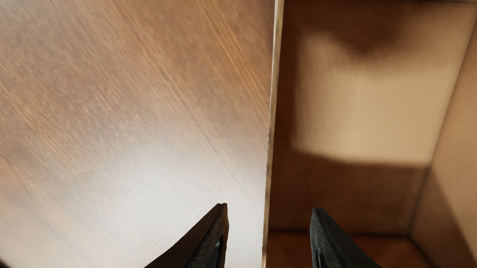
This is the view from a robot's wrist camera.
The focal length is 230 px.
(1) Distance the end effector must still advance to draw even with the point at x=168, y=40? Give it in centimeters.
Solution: around 9 cm
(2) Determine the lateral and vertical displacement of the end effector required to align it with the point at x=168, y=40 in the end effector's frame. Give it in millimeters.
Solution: 69 mm to the left and 64 mm up
